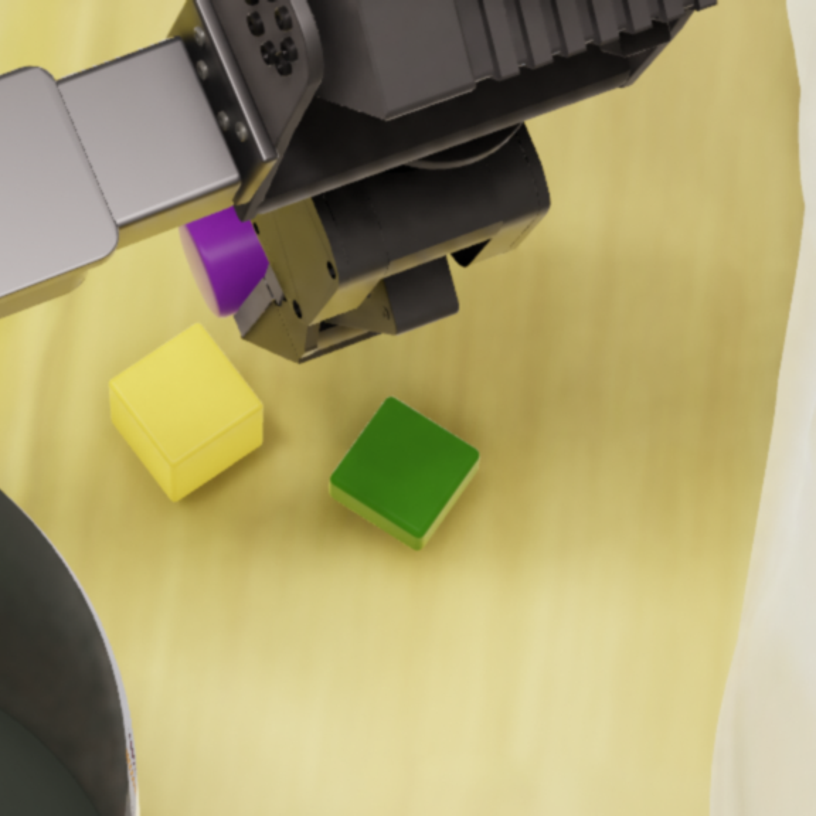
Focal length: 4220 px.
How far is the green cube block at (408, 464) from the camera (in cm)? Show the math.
Actual span: about 3.3 cm
Opposite edges: (371, 522), (436, 423)
Span in the image = sqrt((436 - 371)^2 + (522 - 423)^2) = 118 px
Depth = focal length * actual span / span in the image = 4220 * 3.3 / 118 = 118.0 cm
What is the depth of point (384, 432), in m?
1.164
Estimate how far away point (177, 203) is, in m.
0.886
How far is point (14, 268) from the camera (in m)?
0.879
